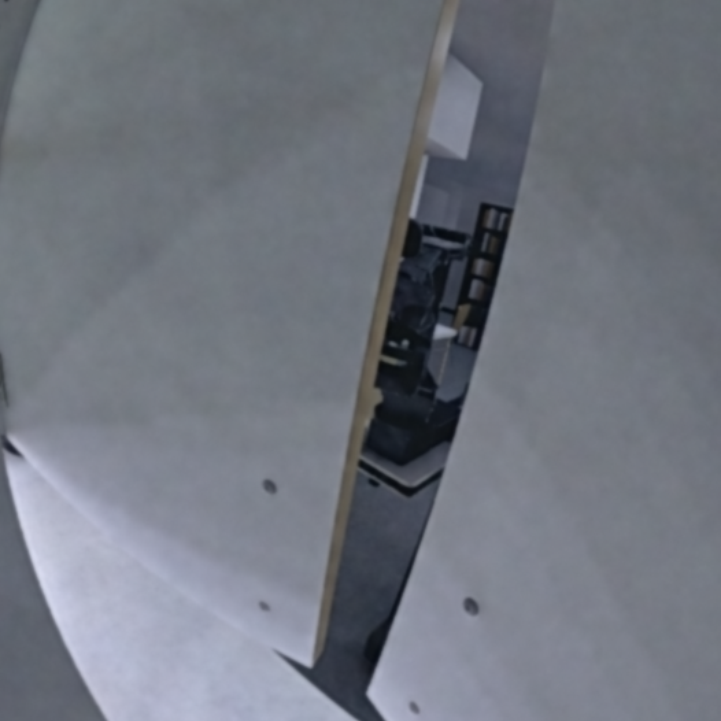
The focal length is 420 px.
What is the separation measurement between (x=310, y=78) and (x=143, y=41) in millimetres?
139

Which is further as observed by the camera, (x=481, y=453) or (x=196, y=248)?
(x=196, y=248)

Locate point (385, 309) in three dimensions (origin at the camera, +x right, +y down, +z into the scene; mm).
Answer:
(10, -21, 174)

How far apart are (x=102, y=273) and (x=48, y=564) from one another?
66.1 cm

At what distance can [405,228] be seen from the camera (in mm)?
165

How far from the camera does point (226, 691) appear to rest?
44.8cm

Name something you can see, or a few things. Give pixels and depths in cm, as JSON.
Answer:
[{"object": "cabinet door", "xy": [232, 363], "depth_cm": 19.6}]

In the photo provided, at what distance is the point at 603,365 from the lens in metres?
0.105

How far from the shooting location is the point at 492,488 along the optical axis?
5.55 inches

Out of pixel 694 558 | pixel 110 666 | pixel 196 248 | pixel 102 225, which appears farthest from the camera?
pixel 110 666

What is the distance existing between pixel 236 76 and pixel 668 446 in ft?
0.732

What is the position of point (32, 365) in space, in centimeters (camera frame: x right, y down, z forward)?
(-29.4, 0.4, 29.9)

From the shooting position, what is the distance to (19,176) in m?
0.263

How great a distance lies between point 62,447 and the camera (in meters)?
0.303

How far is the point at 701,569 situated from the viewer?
0.243ft

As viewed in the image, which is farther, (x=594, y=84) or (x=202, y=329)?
(x=202, y=329)

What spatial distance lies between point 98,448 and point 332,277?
237 millimetres

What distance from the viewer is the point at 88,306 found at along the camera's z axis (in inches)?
9.44
